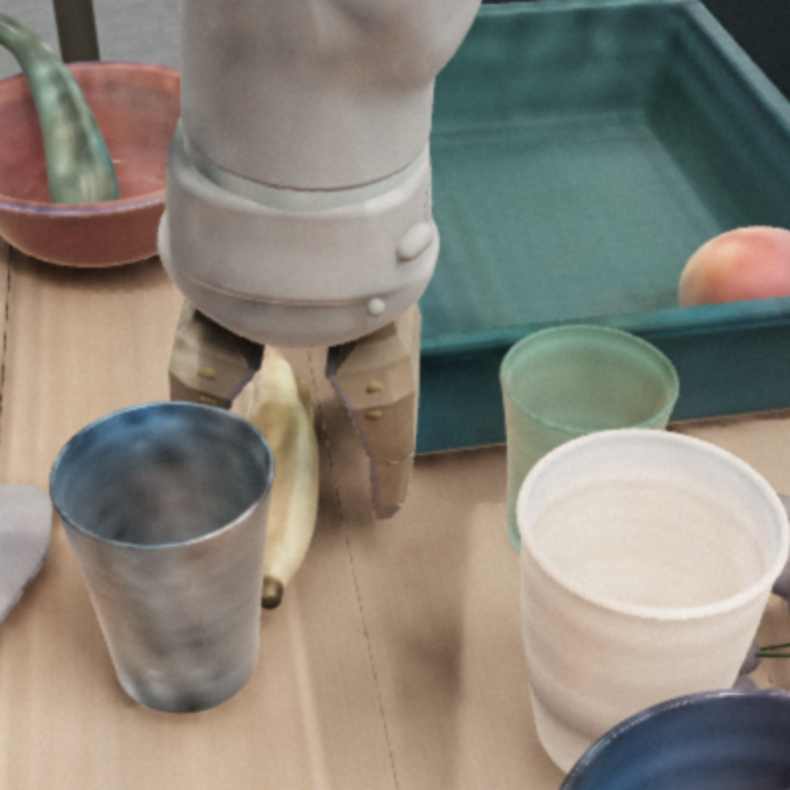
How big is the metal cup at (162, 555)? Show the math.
Physical size ≈ 11.4 cm
Edge pixels: (162, 401), (162, 712)
Size in pixels = 712 - 401 = 311 px
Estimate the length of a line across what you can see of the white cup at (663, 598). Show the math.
Physical size ≈ 8.0 cm
Edge pixels: (521, 605), (769, 593)
Size in pixels = √((769 - 521)² + (605 - 593)²) = 248 px
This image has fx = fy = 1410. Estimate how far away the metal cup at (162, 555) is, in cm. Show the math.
Depth = focal length × physical size / size in pixels = 1410 × 11.4 / 311 = 51.7 cm
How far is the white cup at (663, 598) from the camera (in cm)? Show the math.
Depth = focal length × physical size / size in pixels = 1410 × 8.0 / 248 = 45.5 cm
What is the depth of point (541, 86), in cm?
86.6
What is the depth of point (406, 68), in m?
0.416
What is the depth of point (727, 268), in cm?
65.4
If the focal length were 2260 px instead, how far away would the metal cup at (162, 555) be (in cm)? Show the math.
Depth = focal length × physical size / size in pixels = 2260 × 11.4 / 311 = 82.8 cm
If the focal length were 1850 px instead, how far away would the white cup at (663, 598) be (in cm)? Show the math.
Depth = focal length × physical size / size in pixels = 1850 × 8.0 / 248 = 59.7 cm
